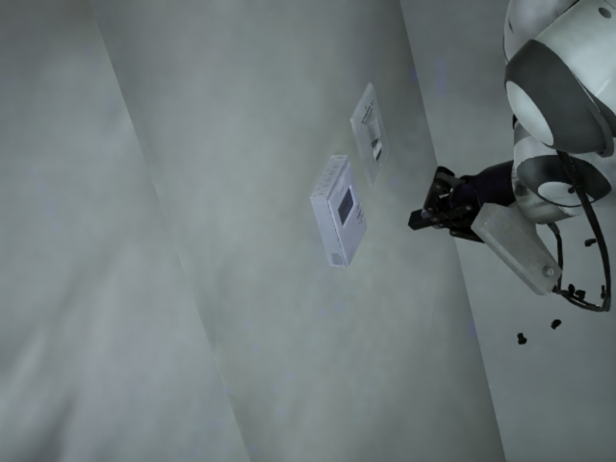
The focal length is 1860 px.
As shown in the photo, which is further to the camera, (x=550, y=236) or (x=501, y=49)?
(x=550, y=236)

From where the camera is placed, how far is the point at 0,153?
1597mm

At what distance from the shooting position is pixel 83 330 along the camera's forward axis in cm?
174.6

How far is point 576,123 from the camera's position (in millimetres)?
1570

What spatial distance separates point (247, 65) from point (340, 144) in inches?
11.45

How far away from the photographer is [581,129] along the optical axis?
157.3cm

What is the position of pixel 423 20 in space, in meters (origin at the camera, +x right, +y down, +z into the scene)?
(0.155, -0.283, 2.505)

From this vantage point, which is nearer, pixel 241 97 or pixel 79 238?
pixel 79 238

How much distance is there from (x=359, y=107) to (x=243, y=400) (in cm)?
45.6

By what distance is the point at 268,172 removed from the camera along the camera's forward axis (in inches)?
84.57

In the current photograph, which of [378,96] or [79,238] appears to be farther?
[378,96]

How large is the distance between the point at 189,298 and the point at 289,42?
389mm

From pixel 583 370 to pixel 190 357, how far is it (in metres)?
1.065

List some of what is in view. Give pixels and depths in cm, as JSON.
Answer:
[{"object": "light switch", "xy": [370, 115], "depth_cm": 240.7}, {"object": "thermostat", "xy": [343, 224], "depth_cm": 230.8}]

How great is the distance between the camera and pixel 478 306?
284.7cm

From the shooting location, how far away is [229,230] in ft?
6.776

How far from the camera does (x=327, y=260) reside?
2327 mm

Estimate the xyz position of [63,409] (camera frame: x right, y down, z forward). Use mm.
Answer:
(-227, 165, 1722)
